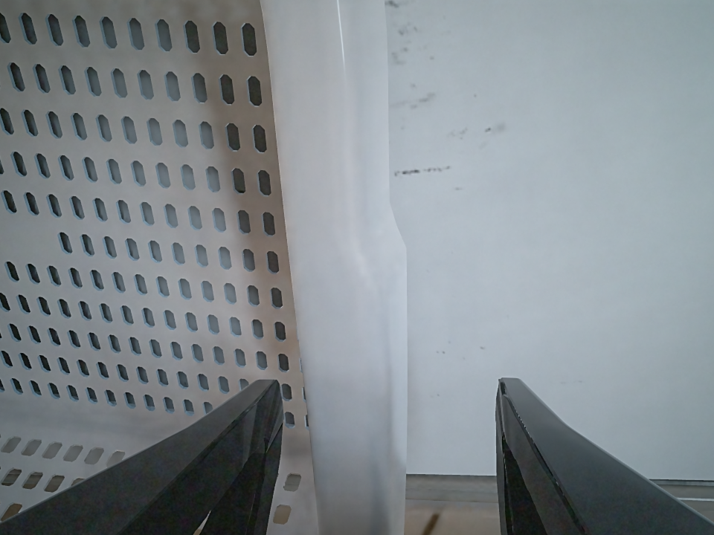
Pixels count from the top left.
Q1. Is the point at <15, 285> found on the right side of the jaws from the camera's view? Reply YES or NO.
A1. NO

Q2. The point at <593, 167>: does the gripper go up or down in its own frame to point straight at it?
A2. up

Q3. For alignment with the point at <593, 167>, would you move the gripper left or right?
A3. right

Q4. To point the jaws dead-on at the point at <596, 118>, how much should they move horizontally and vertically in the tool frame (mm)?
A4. 64 millimetres right; 59 millimetres up

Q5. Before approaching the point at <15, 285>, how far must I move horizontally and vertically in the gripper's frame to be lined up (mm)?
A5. 162 millimetres left; 15 millimetres down

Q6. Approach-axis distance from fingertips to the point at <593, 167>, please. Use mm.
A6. 67 millimetres

